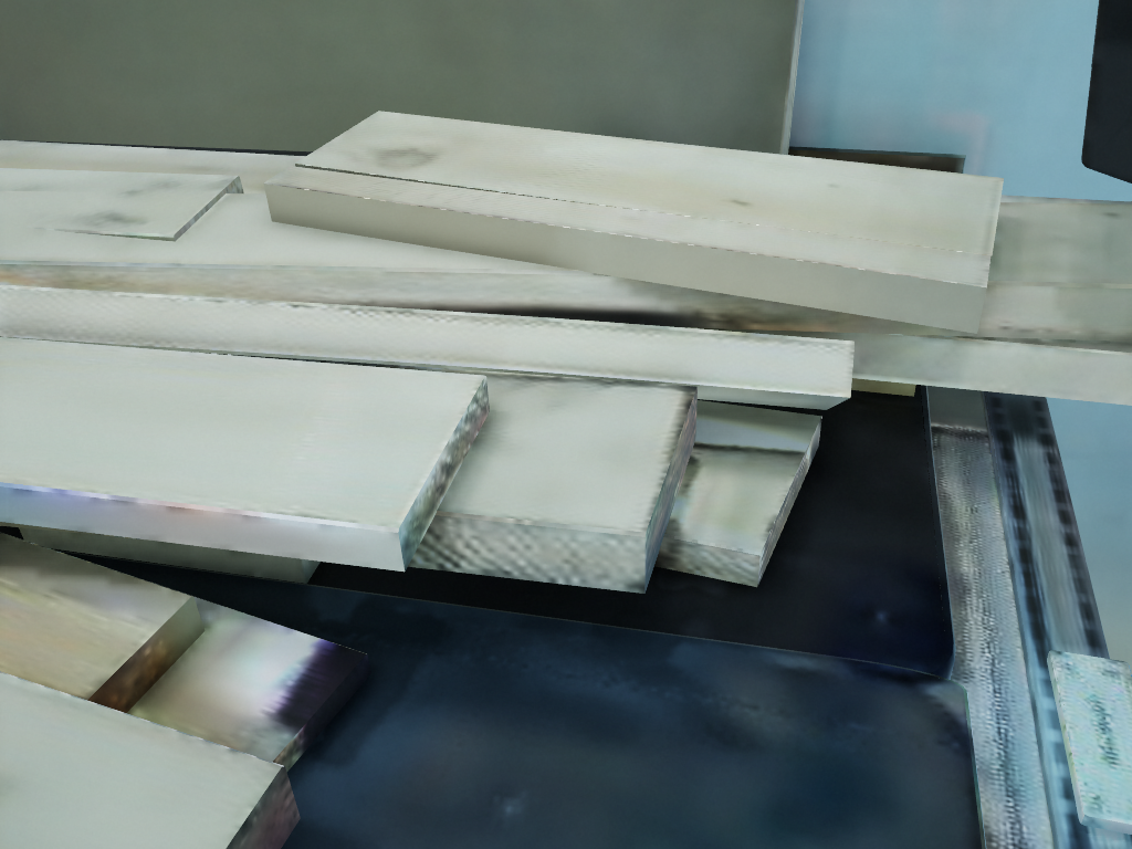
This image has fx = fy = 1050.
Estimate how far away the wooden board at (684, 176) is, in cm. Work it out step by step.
Physical size ≈ 23.8 cm
Edge pixels: (346, 131), (997, 219)
Size in pixels = sqrt((997 - 346)^2 + (219 - 131)^2) = 657 px
Distance from the camera = focal length * physical size / size in pixels = 1050 * 23.8 / 657 = 38.0 cm
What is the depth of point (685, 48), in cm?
64.3
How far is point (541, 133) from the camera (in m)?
0.40
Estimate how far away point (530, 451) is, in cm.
26.0
